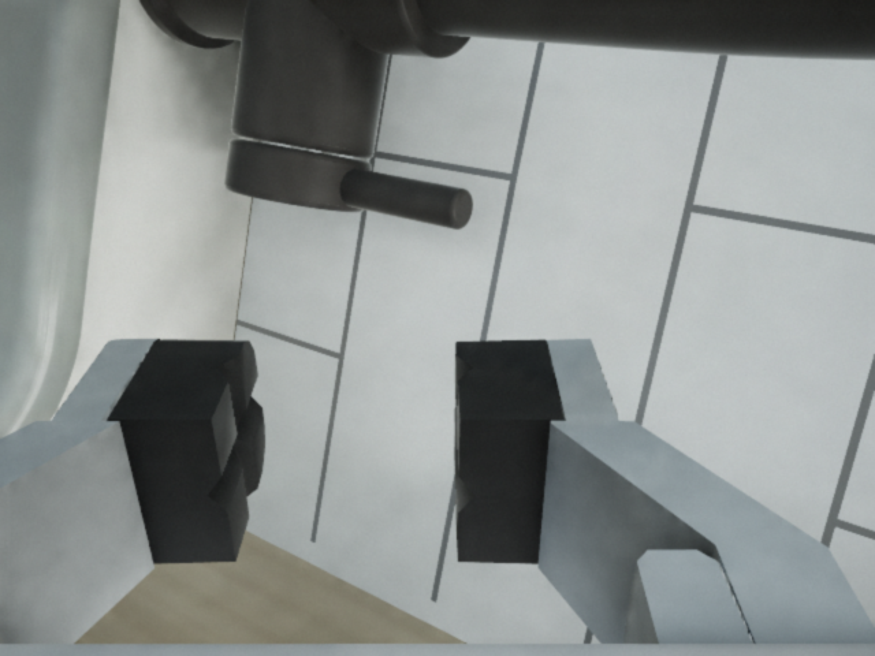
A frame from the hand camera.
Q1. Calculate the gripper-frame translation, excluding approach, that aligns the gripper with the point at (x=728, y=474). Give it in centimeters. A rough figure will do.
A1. Move 6 centimeters right and 5 centimeters down.

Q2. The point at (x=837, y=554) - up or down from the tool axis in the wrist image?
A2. Down in the wrist-cam view.

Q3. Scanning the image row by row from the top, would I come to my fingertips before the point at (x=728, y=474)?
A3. Yes.

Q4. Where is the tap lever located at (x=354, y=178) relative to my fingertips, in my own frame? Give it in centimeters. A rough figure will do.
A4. Roughly 1 centimeter left, 0 centimeters up and 7 centimeters forward.

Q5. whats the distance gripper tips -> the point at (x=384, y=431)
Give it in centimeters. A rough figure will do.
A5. About 10 centimeters from the point at (x=384, y=431).

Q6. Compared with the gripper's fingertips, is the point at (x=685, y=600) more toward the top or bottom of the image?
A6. The point at (x=685, y=600) is closer to the bottom edge than the gripper's fingertips.

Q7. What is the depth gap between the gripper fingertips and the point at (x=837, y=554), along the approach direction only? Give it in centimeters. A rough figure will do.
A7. Approx. 3 centimeters.

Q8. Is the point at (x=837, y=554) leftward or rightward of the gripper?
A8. Should be right.

